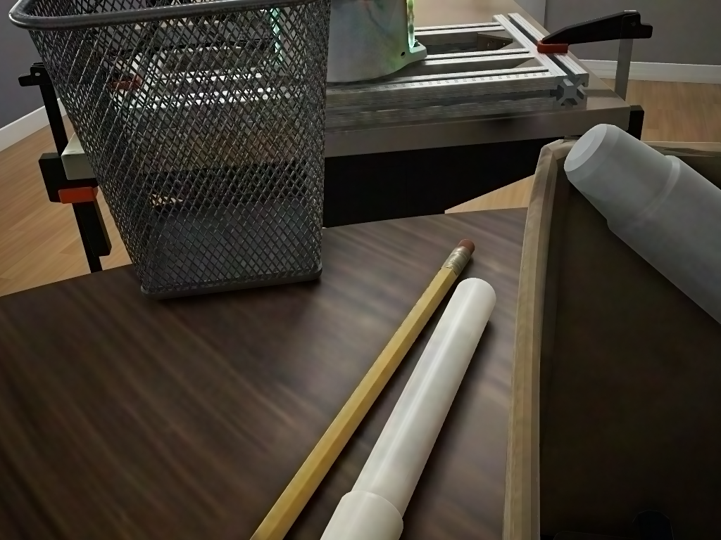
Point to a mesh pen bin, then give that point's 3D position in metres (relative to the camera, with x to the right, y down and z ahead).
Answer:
(272,221), at (-0.031, -0.017, 0.271)

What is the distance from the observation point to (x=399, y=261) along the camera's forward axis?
302mm

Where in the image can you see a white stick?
(440, 374)

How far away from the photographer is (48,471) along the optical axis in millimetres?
221

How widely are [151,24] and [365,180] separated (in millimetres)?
584

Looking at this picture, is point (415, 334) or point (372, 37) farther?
point (372, 37)

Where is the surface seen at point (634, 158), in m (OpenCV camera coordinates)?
(0.041, -0.017, 0.116)

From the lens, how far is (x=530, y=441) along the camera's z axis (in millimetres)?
79

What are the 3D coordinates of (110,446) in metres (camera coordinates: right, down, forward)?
(-0.073, 0.052, 0.227)

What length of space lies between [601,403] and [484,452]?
0.204 feet

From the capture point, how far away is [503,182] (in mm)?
901

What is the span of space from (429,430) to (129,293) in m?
0.139

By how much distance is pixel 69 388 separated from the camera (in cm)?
24.9

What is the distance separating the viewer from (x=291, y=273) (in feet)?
0.945

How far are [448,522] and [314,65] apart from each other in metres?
0.167

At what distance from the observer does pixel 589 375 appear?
6.26 inches

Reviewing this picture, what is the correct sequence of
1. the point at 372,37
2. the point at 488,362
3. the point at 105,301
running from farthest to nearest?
the point at 372,37
the point at 105,301
the point at 488,362

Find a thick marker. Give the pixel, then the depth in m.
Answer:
(636, 206), 0.117 m

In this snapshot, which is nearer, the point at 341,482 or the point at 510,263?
the point at 341,482

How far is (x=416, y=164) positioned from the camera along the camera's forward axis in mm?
879
